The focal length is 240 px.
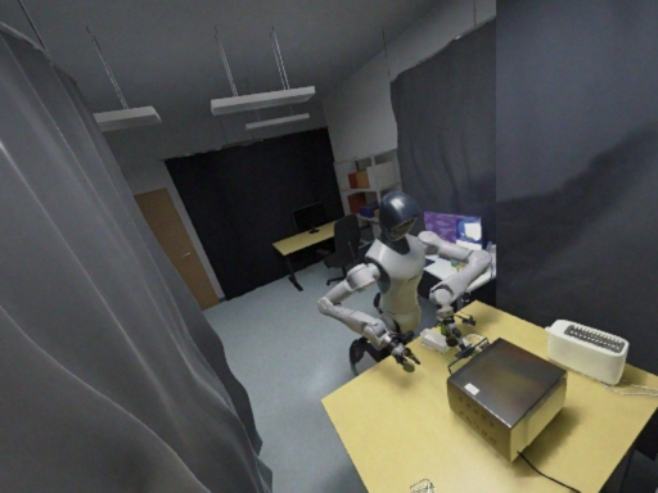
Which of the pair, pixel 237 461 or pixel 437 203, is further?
pixel 437 203

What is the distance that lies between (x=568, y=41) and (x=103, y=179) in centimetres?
193.2

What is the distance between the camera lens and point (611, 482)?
116.7cm

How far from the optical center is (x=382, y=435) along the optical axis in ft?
3.28

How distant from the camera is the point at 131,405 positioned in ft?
1.89

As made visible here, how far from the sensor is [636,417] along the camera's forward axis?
33.83 inches

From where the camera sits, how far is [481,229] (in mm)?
1770

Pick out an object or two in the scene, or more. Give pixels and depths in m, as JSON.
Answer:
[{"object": "white toaster", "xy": [608, 362], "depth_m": 0.938}, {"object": "toaster oven", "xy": [513, 385], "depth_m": 0.869}]

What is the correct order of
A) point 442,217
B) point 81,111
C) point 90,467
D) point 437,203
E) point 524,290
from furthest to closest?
point 437,203
point 442,217
point 524,290
point 81,111
point 90,467

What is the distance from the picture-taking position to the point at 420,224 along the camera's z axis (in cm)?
261.3

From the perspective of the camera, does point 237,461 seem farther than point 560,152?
No

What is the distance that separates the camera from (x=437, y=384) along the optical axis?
3.763 feet

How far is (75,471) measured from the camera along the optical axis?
1.194ft

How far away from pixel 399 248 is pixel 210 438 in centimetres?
113.1

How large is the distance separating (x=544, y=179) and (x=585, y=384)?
0.97 metres

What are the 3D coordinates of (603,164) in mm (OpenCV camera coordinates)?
(1220, -363, 1059)

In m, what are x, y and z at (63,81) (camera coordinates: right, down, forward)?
(-0.983, -0.612, 0.882)

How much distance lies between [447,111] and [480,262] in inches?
50.96
